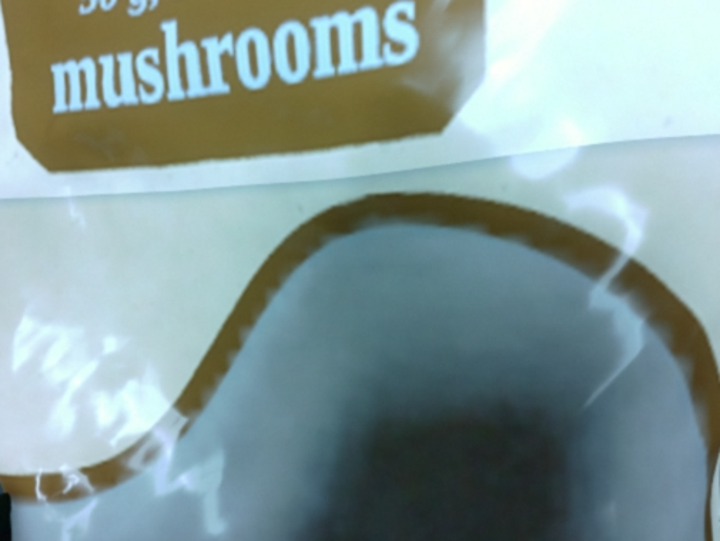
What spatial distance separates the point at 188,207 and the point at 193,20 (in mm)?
24

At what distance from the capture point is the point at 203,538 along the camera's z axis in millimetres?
90

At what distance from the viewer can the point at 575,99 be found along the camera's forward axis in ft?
0.229

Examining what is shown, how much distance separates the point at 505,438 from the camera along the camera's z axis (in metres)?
0.072

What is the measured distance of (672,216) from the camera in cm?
6.8

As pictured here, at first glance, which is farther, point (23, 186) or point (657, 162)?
point (23, 186)

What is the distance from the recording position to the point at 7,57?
9.0 cm

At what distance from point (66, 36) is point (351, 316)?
0.176ft

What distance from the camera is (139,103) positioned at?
0.083m

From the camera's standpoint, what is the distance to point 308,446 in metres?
0.087

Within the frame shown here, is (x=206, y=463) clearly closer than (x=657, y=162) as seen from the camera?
No

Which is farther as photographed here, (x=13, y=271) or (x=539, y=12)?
(x=13, y=271)

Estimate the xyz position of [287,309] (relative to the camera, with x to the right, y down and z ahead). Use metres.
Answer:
(-0.010, 0.005, 0.088)

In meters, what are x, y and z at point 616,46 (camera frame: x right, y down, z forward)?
(0.027, -0.023, 0.070)

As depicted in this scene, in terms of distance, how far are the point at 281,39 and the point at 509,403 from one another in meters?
0.049

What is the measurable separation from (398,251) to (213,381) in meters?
0.034

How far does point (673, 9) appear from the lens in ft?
0.227

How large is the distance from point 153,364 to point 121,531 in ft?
0.075

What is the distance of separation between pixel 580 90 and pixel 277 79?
3.4 cm

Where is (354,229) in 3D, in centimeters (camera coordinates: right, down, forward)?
(-0.1, -0.5, 8.1)

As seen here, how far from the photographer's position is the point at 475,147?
7.2 centimetres
